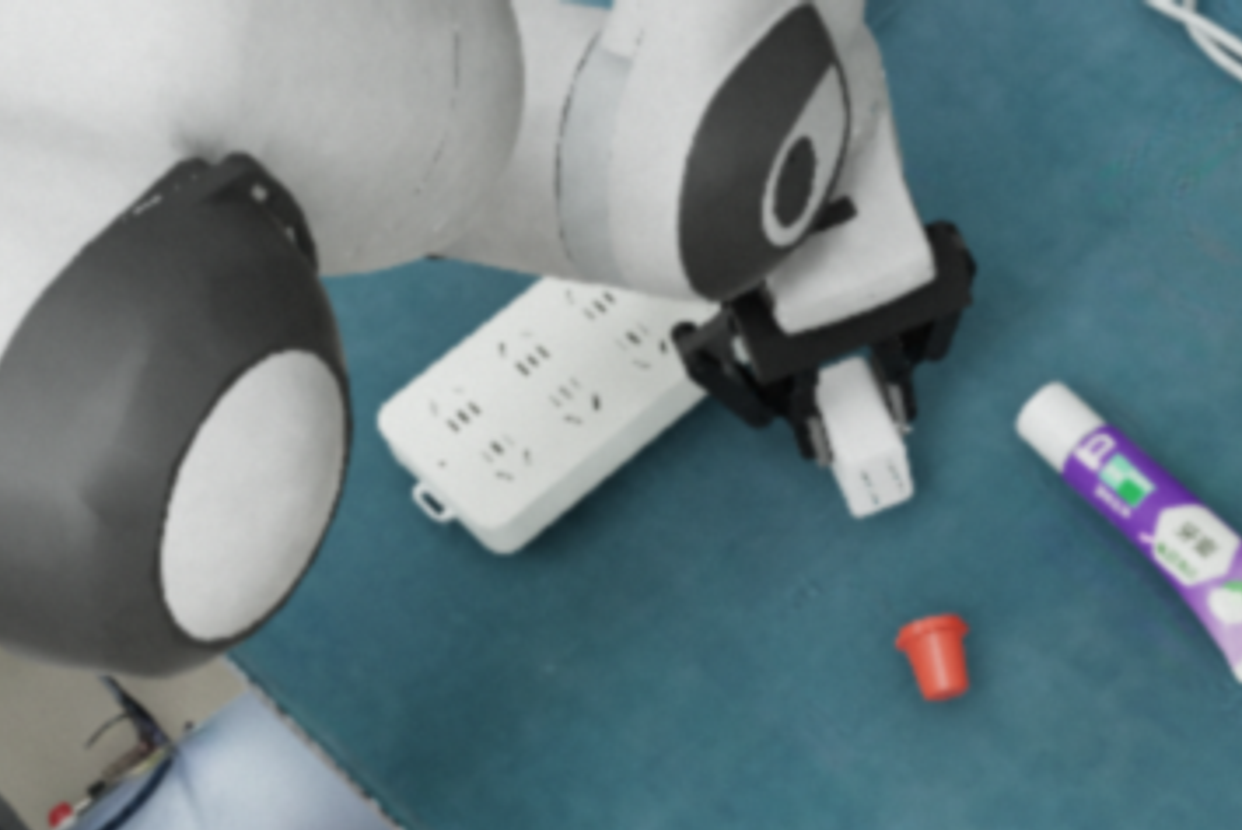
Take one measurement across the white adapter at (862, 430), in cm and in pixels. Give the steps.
Physical size ≈ 6.8 cm
Opposite edges: (844, 360), (883, 507)
Apparent size = √((883 − 844)² + (507 − 360)²) = 152 px
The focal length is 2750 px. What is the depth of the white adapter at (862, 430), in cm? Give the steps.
Depth = focal length × physical size / apparent size = 2750 × 6.8 / 152 = 123.0 cm
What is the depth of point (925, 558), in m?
1.28
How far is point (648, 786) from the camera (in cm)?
124.3
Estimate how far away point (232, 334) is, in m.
0.58
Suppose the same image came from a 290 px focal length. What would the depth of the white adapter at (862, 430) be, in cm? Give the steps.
Depth = focal length × physical size / apparent size = 290 × 6.8 / 152 = 13.0 cm
